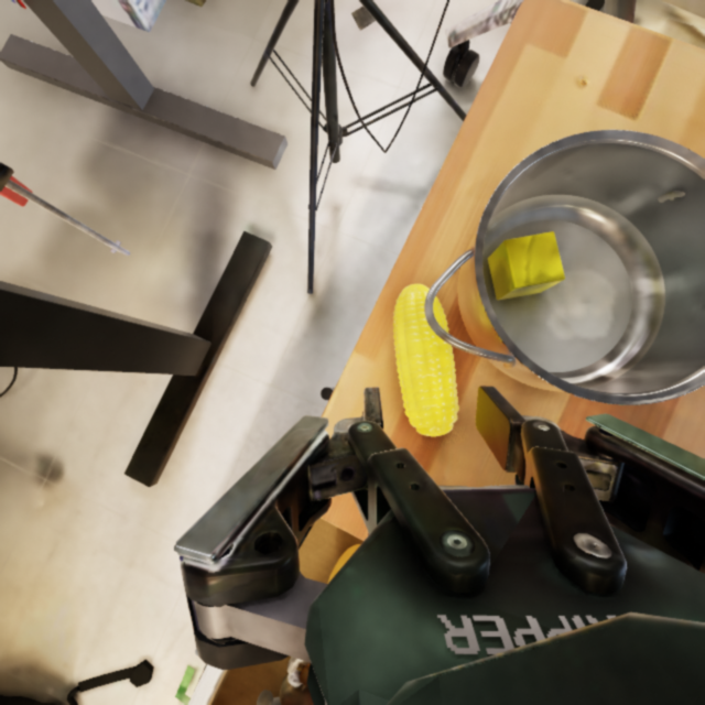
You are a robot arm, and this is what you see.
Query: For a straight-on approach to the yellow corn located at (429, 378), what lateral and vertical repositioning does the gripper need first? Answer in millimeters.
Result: right 6 mm, up 1 mm
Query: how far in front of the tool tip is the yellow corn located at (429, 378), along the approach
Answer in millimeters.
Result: 28 mm
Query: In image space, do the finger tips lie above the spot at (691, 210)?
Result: no
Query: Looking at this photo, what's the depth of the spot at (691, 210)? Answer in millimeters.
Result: 187 mm
